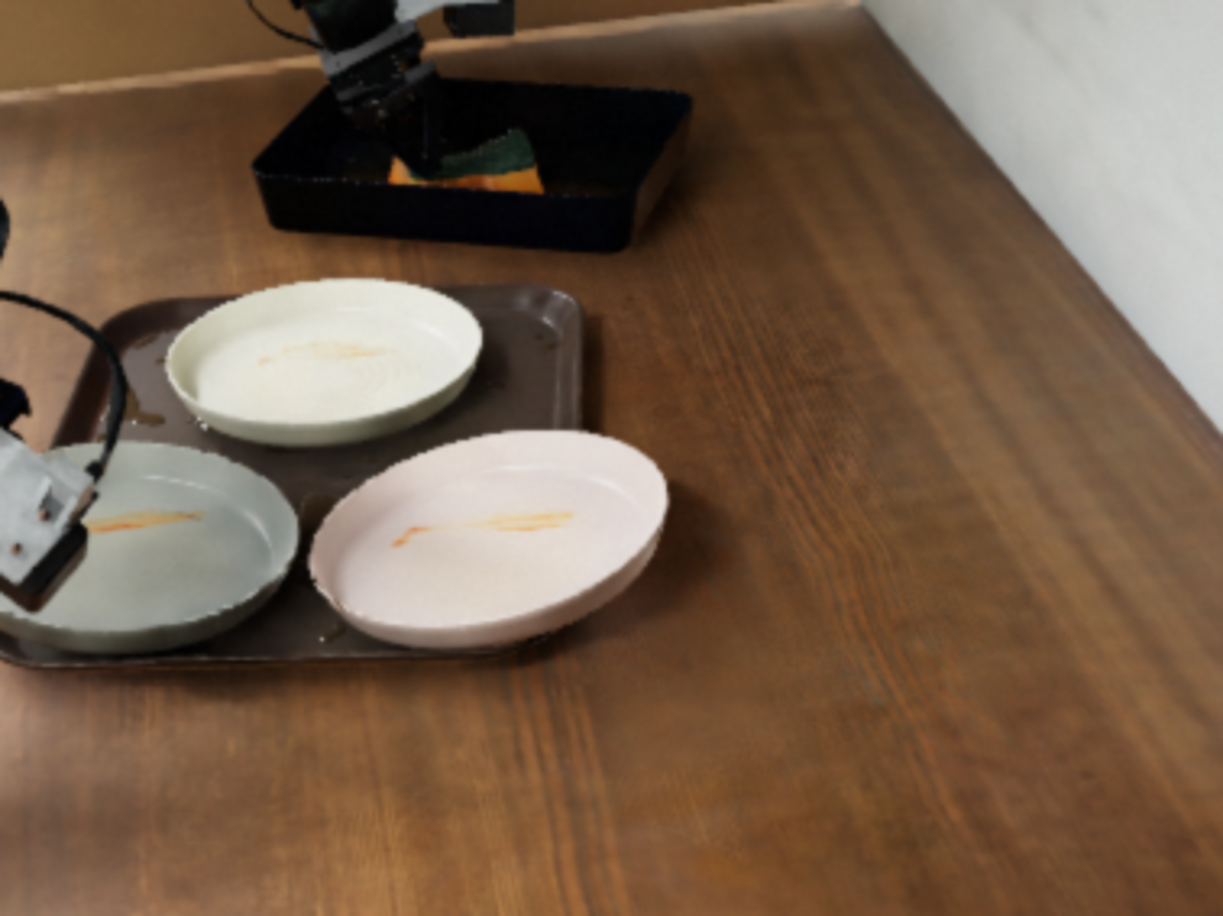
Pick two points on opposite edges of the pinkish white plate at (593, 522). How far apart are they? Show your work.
Actual span: about 18.4 cm
Opposite edges: (314, 585), (666, 496)
Apparent span = sqrt((666 - 314)^2 + (585 - 496)^2) = 363 px
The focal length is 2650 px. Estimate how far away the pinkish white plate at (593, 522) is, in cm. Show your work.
Depth = focal length * actual span / apparent span = 2650 * 18.4 / 363 = 134.3 cm
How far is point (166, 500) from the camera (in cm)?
143.0
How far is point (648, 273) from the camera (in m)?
1.668
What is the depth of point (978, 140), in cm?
181.4
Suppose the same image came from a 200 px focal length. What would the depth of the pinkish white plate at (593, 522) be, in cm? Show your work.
Depth = focal length * actual span / apparent span = 200 * 18.4 / 363 = 10.1 cm
